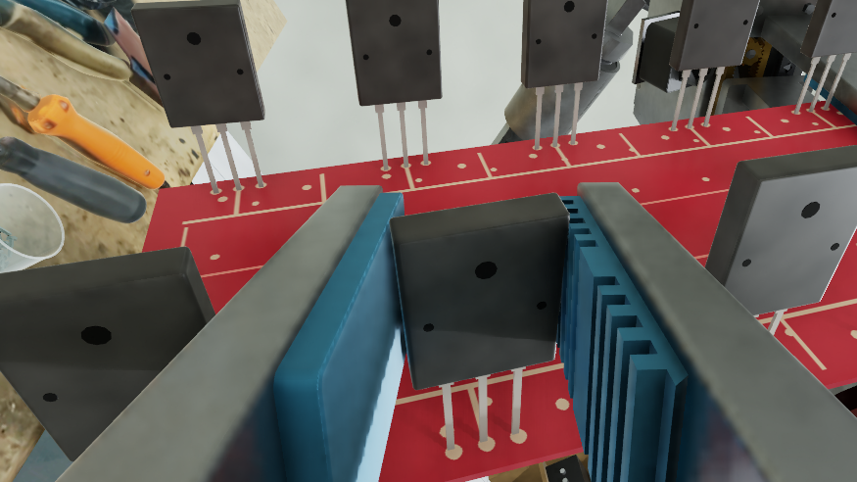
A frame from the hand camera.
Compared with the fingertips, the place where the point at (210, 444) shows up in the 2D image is lower.
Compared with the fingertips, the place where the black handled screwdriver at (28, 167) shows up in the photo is higher.
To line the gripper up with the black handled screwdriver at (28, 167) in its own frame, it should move 0.297 metres left and 0.056 metres down.
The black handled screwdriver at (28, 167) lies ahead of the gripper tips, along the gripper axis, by 0.321 metres.
